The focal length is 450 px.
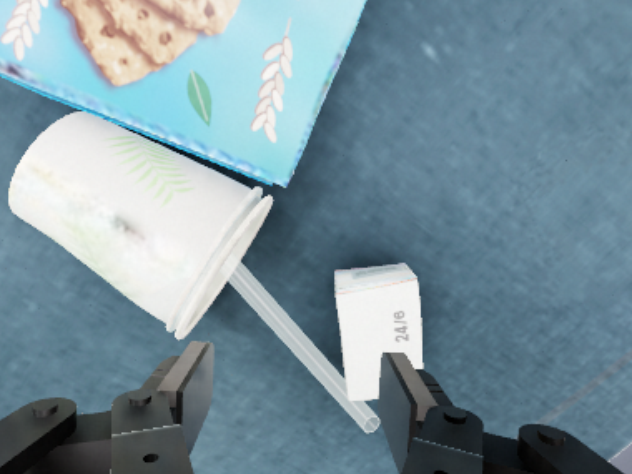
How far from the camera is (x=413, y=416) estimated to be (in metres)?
0.11

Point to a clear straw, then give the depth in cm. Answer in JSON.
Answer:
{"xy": [328, 380], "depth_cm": 23.4}

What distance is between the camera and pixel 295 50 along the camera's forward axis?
15.0cm

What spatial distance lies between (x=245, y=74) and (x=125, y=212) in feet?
0.21

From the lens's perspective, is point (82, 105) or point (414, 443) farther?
point (82, 105)

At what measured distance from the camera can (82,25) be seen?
14.9 centimetres

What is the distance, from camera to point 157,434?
0.265 feet

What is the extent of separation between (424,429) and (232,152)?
0.11 metres

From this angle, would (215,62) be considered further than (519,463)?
Yes

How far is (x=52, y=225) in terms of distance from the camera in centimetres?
16.5

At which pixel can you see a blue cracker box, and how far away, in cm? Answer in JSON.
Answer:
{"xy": [20, 15], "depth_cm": 14.7}

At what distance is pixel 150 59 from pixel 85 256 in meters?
0.08

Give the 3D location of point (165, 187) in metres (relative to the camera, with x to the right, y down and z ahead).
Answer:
(-0.056, -0.019, 0.164)

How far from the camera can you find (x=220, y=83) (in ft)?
0.50

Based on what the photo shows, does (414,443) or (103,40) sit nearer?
(414,443)

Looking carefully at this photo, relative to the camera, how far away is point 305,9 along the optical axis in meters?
0.14

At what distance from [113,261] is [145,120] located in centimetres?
5.3

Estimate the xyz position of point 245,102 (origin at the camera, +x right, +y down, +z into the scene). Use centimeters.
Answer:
(-2.5, -4.7, 15.5)

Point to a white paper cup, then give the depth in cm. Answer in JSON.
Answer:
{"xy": [213, 273], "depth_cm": 15.6}

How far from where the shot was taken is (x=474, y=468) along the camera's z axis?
0.258 feet
